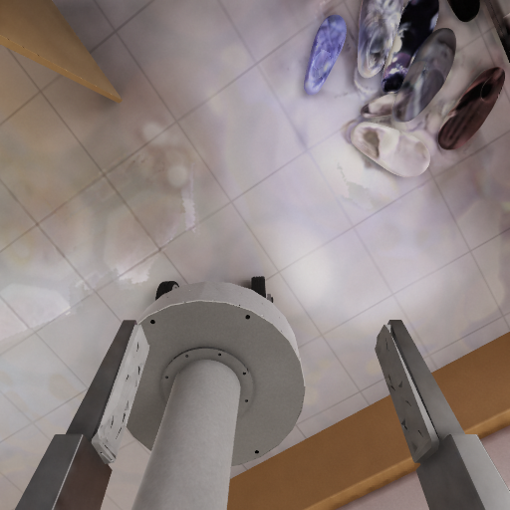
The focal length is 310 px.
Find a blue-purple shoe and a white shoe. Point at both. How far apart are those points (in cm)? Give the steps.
Blue-purple shoe: at (323, 48), depth: about 88.9 cm
White shoe: at (393, 150), depth: about 96.2 cm
Gap in the image plane: about 35.4 cm
Depth gap = 96.2 - 88.9 = 7.3 cm
Straight-line distance = sqrt(gap in the image plane^2 + depth gap^2) = sqrt(35.4^2 + 7.3^2) = 36.1 cm
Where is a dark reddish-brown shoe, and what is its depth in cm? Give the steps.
Location: (472, 108)
Edges: (460, 98), (485, 119)
Span in the image = sqrt((485 - 460)^2 + (119 - 98)^2) = 33 px
True span: about 9.7 cm
Depth = focal length * true span / span in the image = 310 * 9.7 / 33 = 91.1 cm
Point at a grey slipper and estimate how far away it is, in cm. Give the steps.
Location: (430, 56)
Edges: (409, 68), (443, 84)
Span in the image = sqrt((443 - 409)^2 + (84 - 68)^2) = 38 px
True span: about 10.7 cm
Depth = focal length * true span / span in the image = 310 * 10.7 / 38 = 87.3 cm
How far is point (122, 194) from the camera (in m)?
1.060
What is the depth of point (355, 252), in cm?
111.1
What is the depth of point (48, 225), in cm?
108.7
